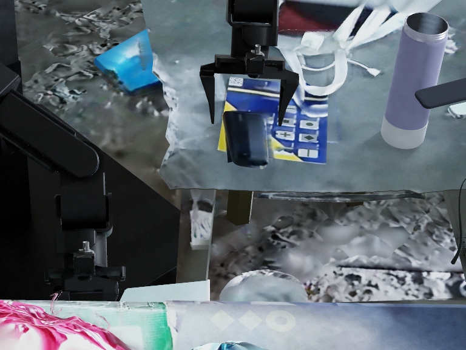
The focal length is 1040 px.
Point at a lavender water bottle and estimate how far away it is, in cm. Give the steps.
Location: (412, 55)
Opposite edges: (400, 148), (429, 12)
Span in pixels = √((429 − 400)² + (148 − 12)²) = 139 px
Physical span ≈ 21.4 cm
Distance = focal length × physical span ÷ span in pixels = 1040 × 21.4 ÷ 139 = 160.1 cm
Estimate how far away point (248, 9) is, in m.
1.516
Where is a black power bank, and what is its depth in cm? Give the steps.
Location: (248, 137)
Opposite edges: (225, 141), (266, 138)
Span in pixels = √((266 − 225)² + (141 − 138)²) = 41 px
Physical span ≈ 6.3 cm
Distance = focal length × physical span ÷ span in pixels = 1040 × 6.3 ÷ 41 = 159.8 cm
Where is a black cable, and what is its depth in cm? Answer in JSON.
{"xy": [459, 250], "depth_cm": 154.0}
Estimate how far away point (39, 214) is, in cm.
193.8
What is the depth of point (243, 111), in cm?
166.9
